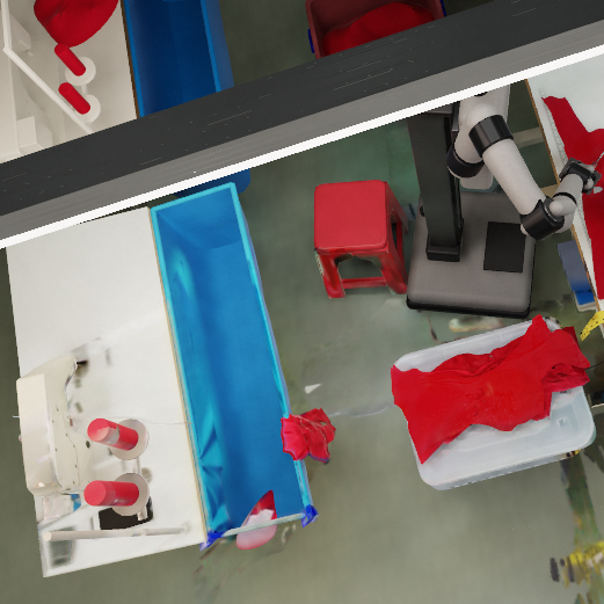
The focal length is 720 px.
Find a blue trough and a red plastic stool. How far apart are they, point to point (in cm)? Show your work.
Blue trough: at (245, 424), depth: about 246.9 cm
Red plastic stool: at (355, 219), depth: about 261.0 cm
Offset in the image plane: about 81.3 cm
Depth offset = 261.0 - 246.9 = 14.1 cm
Distance = sqrt(offset in the image plane^2 + depth offset^2) = sqrt(81.3^2 + 14.1^2) = 82.5 cm
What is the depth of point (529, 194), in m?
1.626
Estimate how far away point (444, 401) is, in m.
2.129
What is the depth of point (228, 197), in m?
2.411
